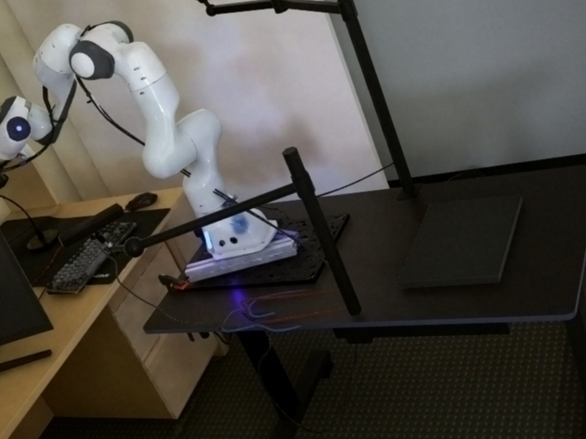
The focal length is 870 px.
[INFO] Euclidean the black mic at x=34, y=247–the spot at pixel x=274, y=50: 1.09 m
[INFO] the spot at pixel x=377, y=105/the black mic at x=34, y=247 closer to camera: The spot at pixel x=377, y=105
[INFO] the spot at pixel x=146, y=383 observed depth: 3.05 m
